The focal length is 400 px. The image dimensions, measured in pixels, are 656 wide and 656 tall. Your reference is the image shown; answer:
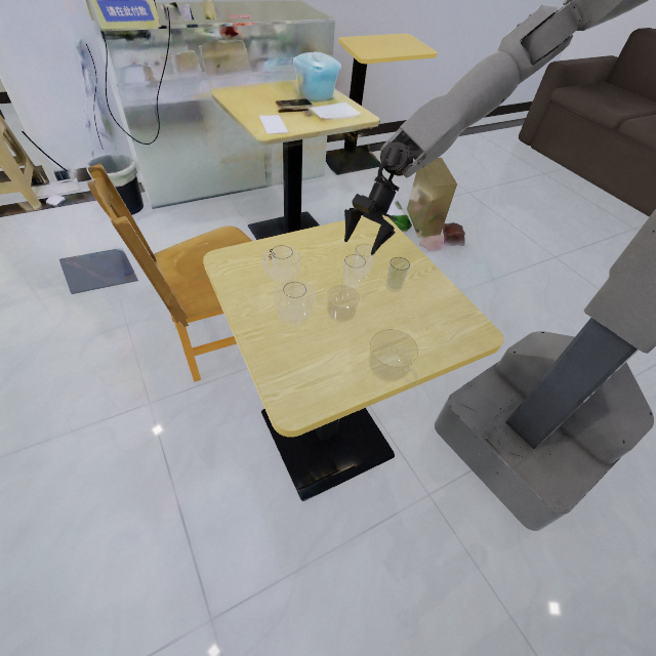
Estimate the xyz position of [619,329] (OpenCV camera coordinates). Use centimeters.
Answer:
(69.3, 0.4, 95.5)

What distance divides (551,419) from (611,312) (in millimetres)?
438

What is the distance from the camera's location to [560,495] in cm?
126.2

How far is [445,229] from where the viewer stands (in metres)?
2.542

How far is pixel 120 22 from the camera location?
182.6cm

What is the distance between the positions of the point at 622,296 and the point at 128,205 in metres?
2.488

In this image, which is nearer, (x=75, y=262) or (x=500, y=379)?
(x=500, y=379)

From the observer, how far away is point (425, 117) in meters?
0.894

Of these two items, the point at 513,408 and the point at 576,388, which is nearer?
the point at 576,388

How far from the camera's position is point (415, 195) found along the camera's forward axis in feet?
8.414

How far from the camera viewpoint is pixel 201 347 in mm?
1601

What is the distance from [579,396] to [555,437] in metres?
0.334

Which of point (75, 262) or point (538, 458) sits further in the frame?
point (75, 262)

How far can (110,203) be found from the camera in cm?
125.7

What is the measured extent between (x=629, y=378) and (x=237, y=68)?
2.429 meters

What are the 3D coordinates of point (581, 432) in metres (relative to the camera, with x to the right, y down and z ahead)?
(0.856, 0.351, 1.358)

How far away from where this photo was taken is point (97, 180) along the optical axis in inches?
47.82

